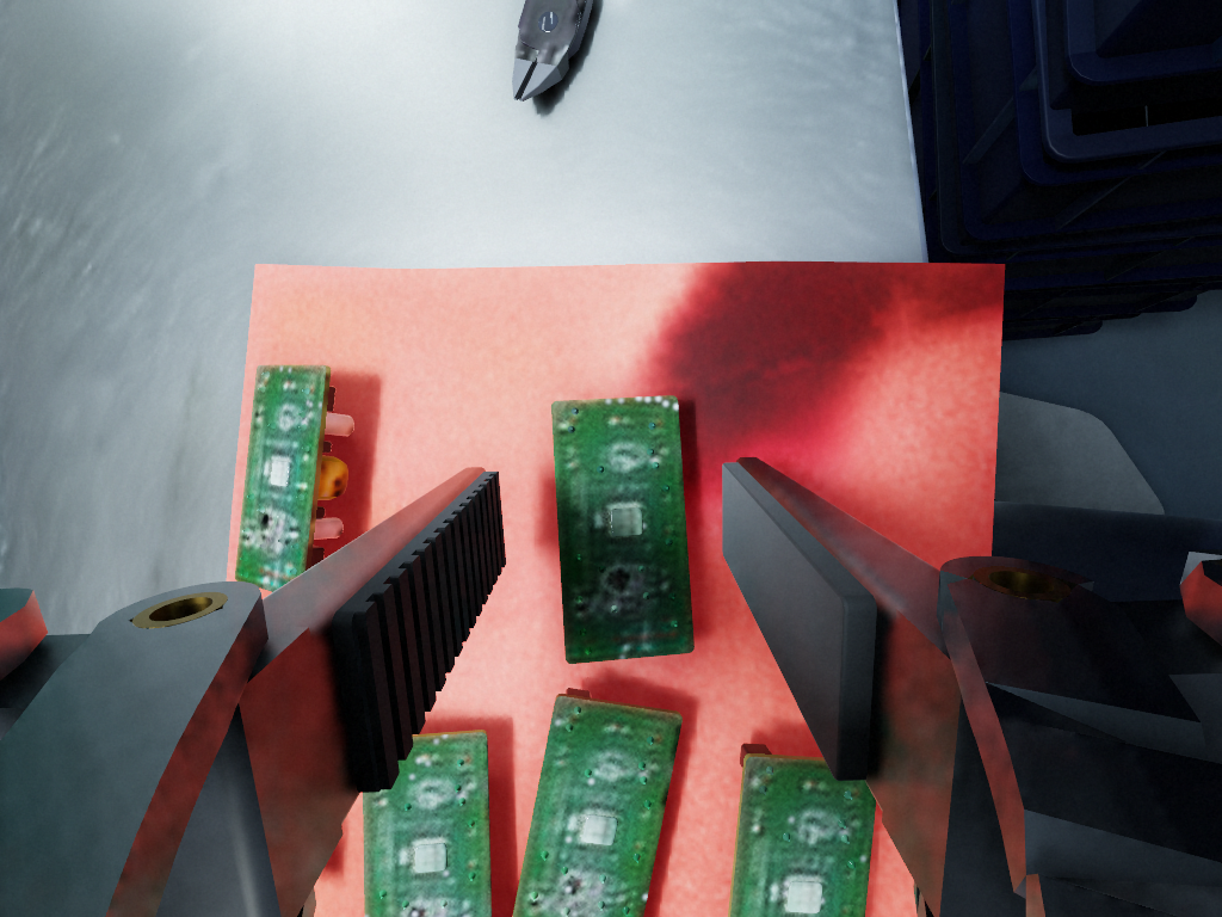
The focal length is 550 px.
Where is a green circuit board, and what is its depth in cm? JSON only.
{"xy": [610, 478], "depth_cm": 12.2}
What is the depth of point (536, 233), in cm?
14.6
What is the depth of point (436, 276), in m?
0.15
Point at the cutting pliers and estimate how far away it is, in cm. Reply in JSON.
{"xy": [549, 38], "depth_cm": 13.9}
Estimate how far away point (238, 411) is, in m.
0.16
